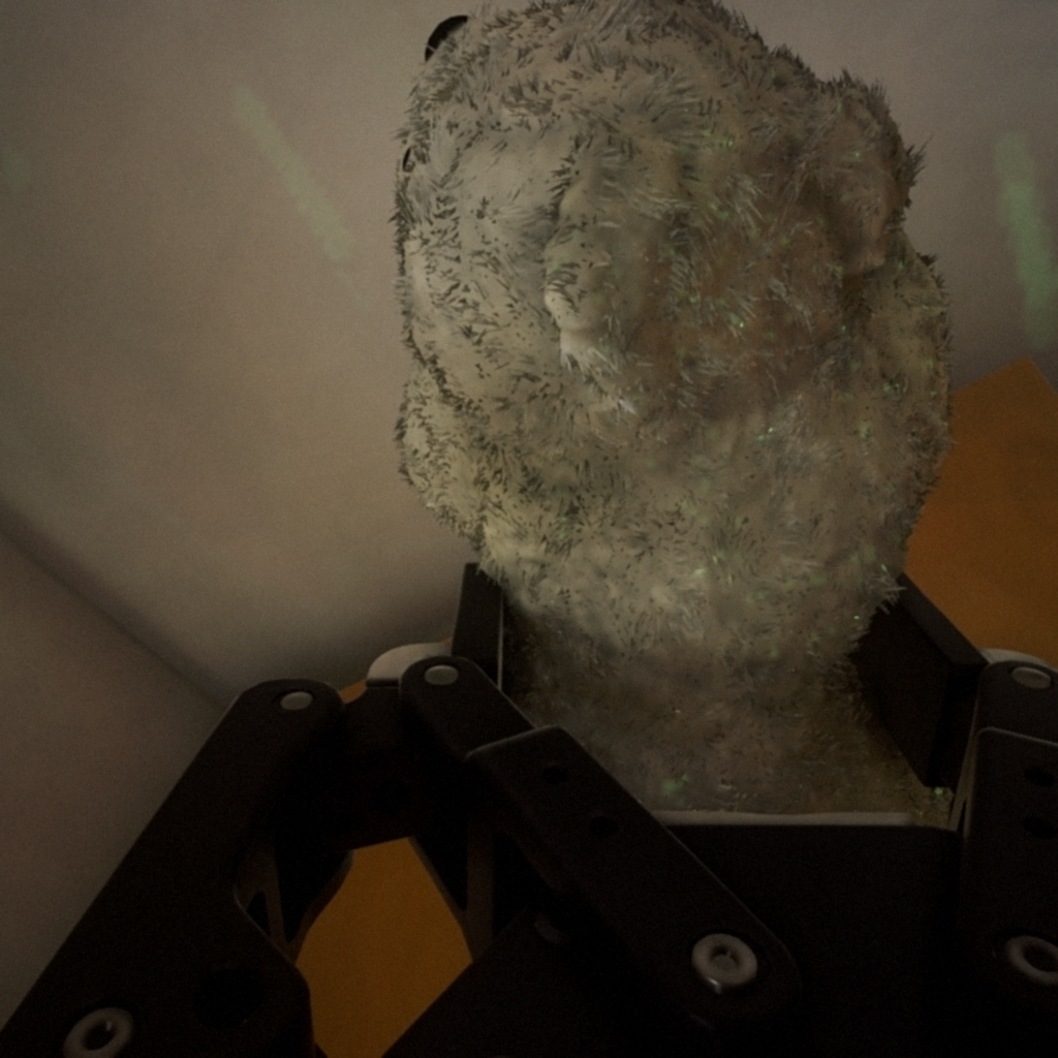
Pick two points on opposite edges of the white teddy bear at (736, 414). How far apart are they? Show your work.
Actual size ≈ 10.1 cm
Edges: (398, 414), (956, 414)
Apparent size = 956 − 398 = 558 px
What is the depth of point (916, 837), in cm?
9.5
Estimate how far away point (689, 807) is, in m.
0.129
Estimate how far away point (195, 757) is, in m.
0.102
